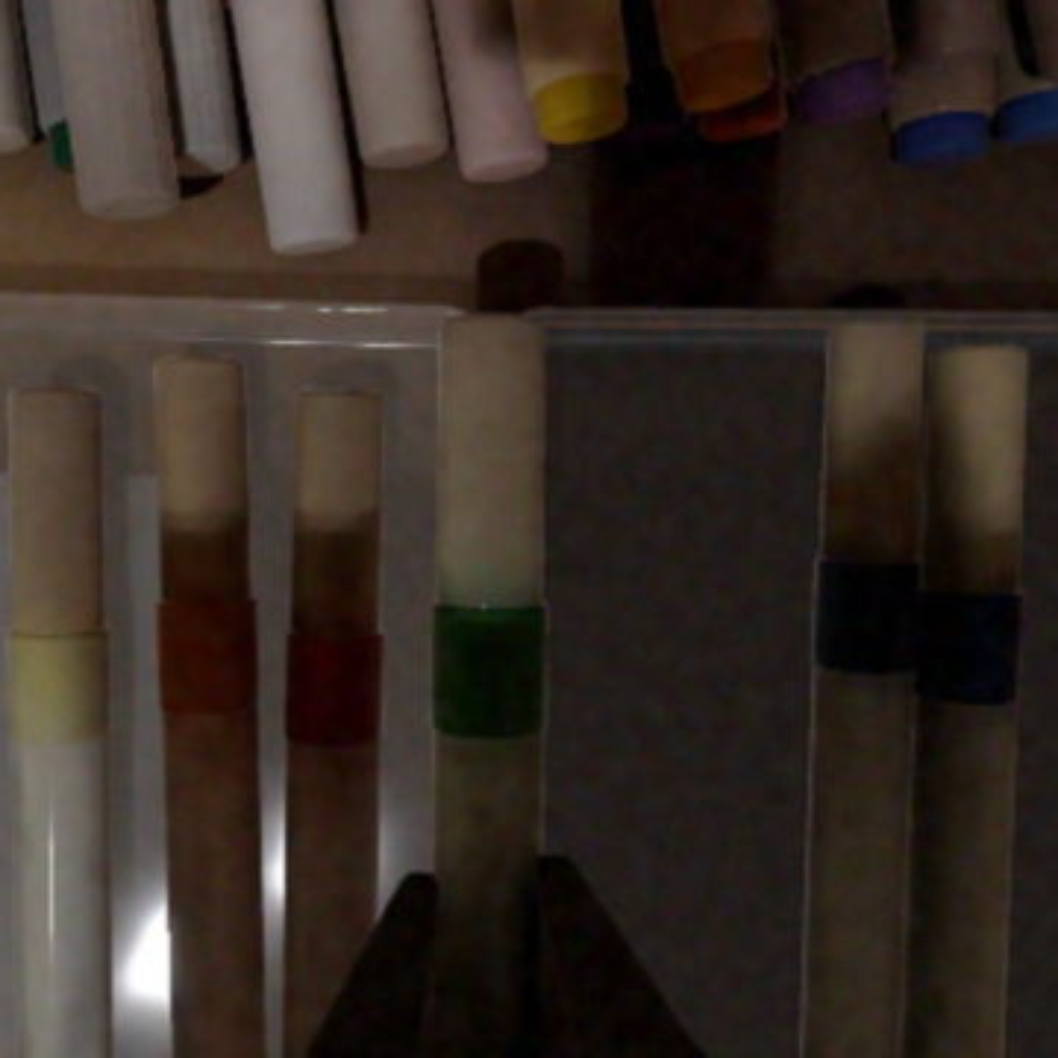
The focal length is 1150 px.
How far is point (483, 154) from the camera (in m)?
0.121
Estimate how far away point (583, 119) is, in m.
0.113
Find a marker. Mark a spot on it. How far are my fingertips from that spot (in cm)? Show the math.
Where the fingertips would meet: pixel (485, 914), depth ≈ 11.1 cm
Marker: pixel (506, 368), depth ≈ 10.1 cm
Ahead = object depth - fingertip depth = 10.1 - 11.1 = -1.0 cm
Right of the fingertips ≈ 0.2 cm
Down from the fingertips ≈ -5.2 cm
Total distance = √(ahead² + right² + down²) = √((-1.0)² + 0.2² + (-5.2)²) = 5.3 cm
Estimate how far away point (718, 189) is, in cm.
13.0
